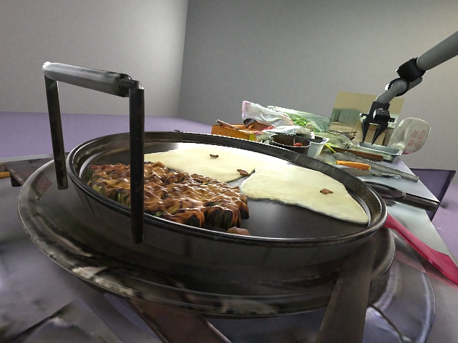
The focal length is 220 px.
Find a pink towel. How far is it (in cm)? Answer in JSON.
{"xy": [444, 261], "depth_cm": 39.6}
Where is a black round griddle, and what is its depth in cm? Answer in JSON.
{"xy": [304, 236], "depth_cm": 29.4}
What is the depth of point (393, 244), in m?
0.337
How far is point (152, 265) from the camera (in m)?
0.226
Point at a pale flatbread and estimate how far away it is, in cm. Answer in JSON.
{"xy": [308, 190], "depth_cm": 44.6}
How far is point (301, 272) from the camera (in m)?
0.250
